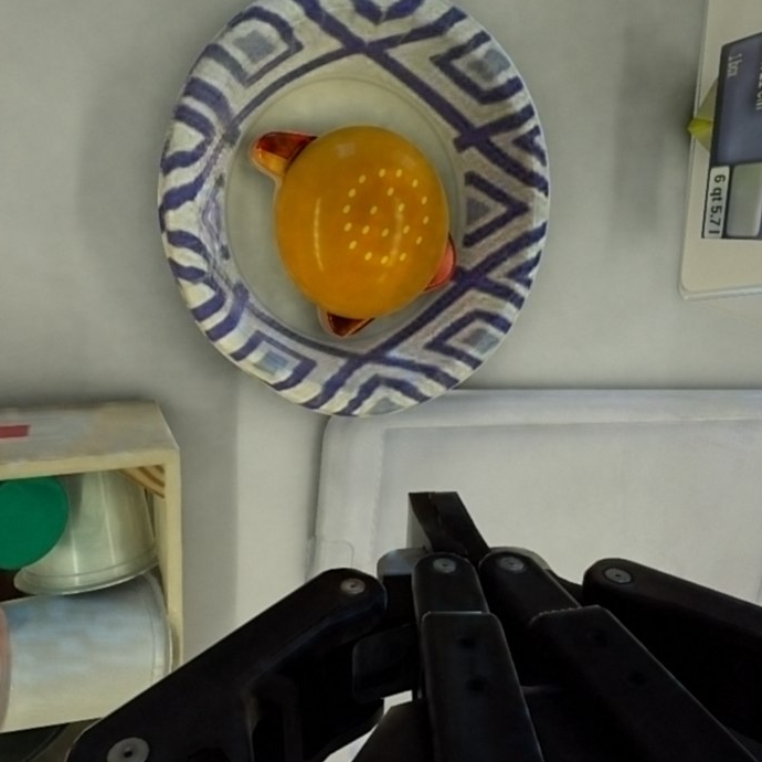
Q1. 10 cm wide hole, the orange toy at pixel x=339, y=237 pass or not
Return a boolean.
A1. True

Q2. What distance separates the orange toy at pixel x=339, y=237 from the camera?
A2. About 9.1 in.

